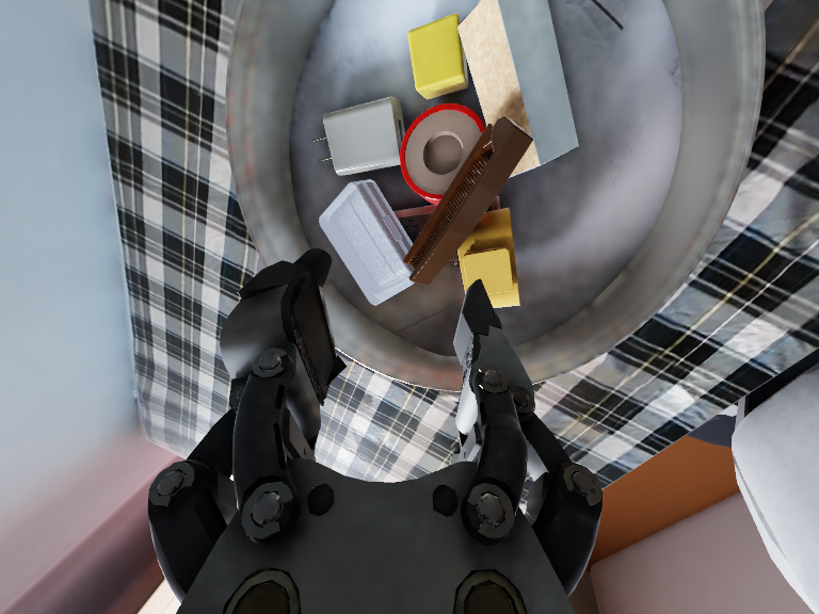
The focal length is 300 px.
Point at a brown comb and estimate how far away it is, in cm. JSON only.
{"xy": [483, 183], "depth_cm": 14.2}
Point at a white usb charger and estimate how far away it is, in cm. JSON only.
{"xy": [356, 139], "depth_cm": 19.0}
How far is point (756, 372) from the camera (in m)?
0.212
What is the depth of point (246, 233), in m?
0.275
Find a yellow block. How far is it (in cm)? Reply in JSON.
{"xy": [433, 75], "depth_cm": 16.0}
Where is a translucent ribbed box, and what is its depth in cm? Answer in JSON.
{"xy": [355, 219], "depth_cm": 20.3}
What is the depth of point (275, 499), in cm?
5.5
